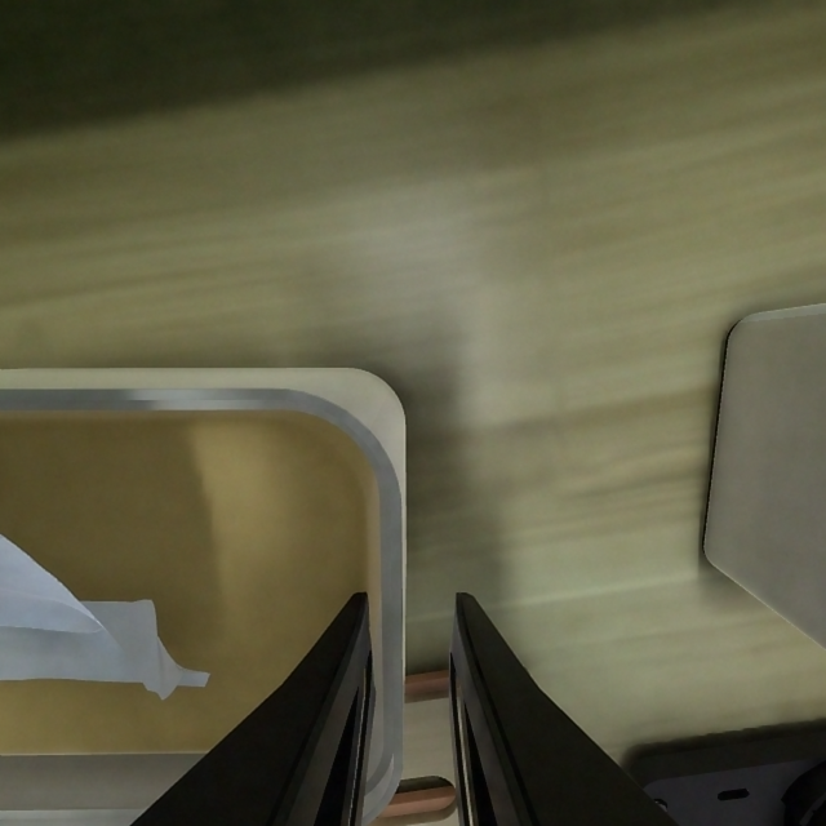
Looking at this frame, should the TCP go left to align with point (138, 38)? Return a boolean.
true

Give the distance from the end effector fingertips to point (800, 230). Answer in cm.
21 centimeters

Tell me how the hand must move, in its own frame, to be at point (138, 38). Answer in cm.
left 10 centimeters / up 17 centimeters / forward 10 centimeters

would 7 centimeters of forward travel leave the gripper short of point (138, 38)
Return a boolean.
true

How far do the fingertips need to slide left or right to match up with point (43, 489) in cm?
left 9 centimeters

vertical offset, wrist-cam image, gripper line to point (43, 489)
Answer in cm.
up 3 centimeters

